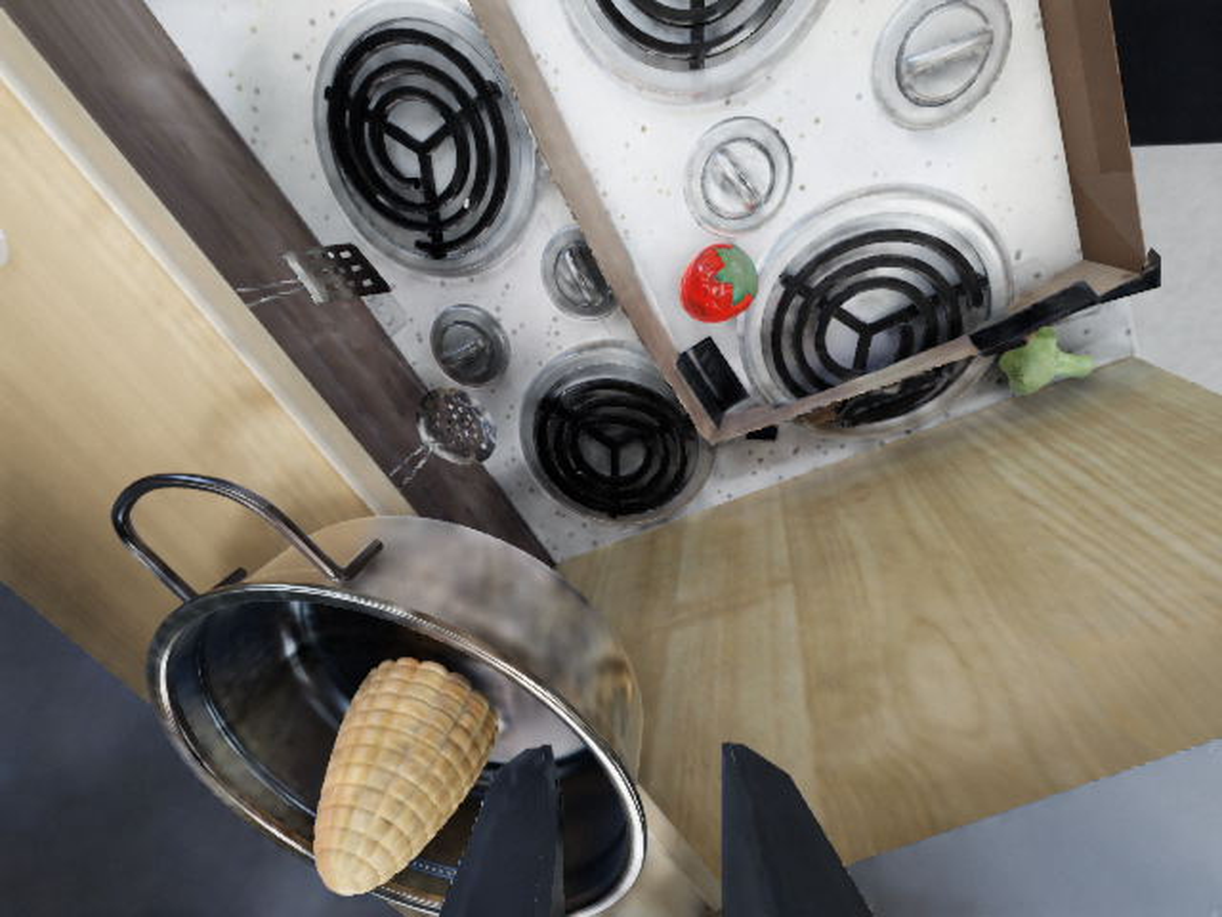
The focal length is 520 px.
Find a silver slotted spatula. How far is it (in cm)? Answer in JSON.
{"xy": [304, 266], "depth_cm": 23.7}
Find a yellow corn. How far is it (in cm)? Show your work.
Location: (409, 782)
Opposite edges: (332, 749), (454, 810)
Apparent size = √((454 − 332)² + (810 − 749)²) = 136 px
True size ≈ 2.9 cm
Distance from the camera = focal length × true size / apparent size = 520 × 2.9 / 136 = 11.1 cm
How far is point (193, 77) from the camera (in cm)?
29.7
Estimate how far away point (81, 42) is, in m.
0.248
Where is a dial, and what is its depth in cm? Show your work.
Location: (953, 56)
Opposite edges: (913, 24), (971, 83)
Apparent size = √((971 − 913)² + (83 − 24)²) = 83 px
True size ≈ 3.5 cm
Distance from the camera = focal length × true size / apparent size = 520 × 3.5 / 83 = 21.9 cm
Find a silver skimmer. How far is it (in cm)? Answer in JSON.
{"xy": [468, 453], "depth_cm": 28.2}
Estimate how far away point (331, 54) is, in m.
0.272
